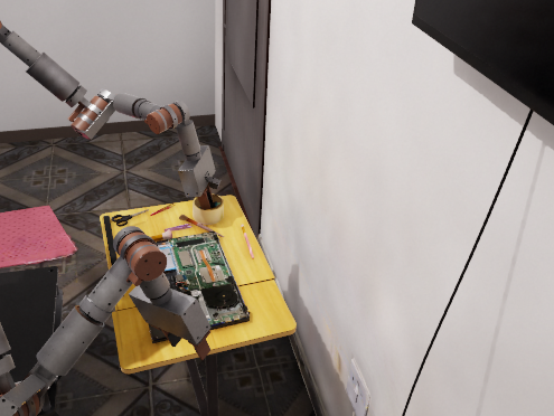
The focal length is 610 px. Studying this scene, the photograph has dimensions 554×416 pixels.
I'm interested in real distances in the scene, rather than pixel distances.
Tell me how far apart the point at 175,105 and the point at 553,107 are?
1117 millimetres

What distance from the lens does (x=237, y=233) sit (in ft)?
5.653

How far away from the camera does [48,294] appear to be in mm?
1767

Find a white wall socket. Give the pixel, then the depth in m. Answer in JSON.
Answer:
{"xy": [358, 388], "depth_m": 1.526}

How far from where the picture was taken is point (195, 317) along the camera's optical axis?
1133mm

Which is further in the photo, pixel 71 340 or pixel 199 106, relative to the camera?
pixel 199 106

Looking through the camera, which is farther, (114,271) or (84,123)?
(84,123)

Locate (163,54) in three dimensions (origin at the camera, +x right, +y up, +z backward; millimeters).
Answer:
(-613, 836, -3333)

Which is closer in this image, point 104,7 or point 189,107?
point 104,7

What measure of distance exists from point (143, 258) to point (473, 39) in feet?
1.956

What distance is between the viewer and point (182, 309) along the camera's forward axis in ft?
3.654

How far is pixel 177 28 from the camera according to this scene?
10.762ft

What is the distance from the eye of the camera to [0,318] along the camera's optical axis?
1687 millimetres

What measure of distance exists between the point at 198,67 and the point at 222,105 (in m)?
0.326

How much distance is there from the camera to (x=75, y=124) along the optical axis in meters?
1.745

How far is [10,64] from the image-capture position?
3.118 meters

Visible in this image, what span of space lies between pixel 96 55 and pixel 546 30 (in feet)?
9.628

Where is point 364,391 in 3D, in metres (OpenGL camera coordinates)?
(0.212, -0.445, -1.489)
